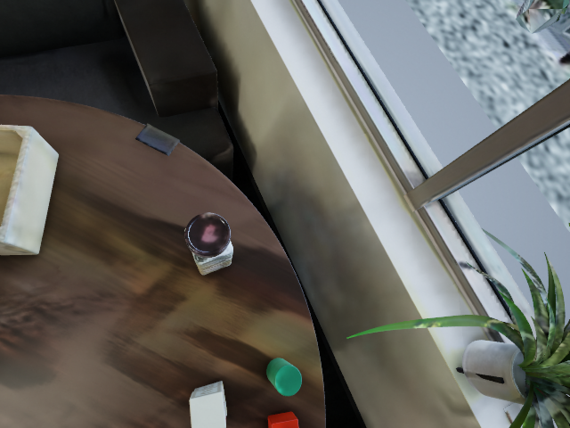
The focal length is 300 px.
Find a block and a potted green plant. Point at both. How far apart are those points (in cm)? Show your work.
Block: at (207, 405), depth ≈ 28.1 cm
Potted green plant: at (489, 366), depth ≈ 52.3 cm
Gap in the image plane ≈ 43.5 cm
Depth gap = 52.3 − 28.1 = 24.2 cm
Total distance = √(gap in the image plane² + depth gap²) = √(43.5² + 24.2²) = 49.8 cm
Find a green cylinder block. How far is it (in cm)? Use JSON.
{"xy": [282, 378], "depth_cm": 30.1}
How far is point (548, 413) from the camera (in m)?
0.439
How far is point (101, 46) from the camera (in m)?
1.176
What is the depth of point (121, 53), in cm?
118.3
